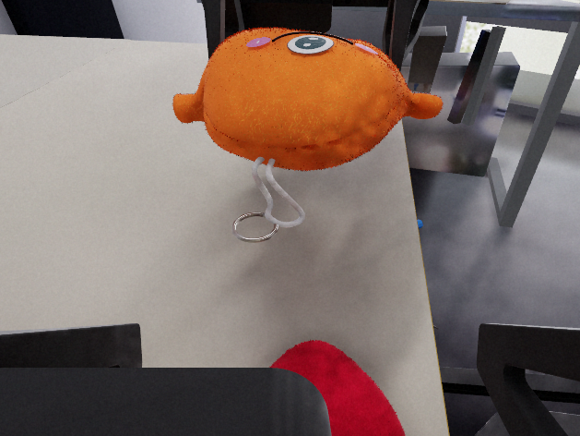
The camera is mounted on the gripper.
Q1. Could you tell me how far apart the point at (94,169) and the orange plush toy at pixel (316,127) really are?
A1. About 250 millimetres

Q2. Give me the depth of the orange plush toy at pixel (316,127).
A2. About 120 millimetres

Q3. Tell me the distance between the point at (215,199) and the point at (85,158).
A3. About 128 millimetres

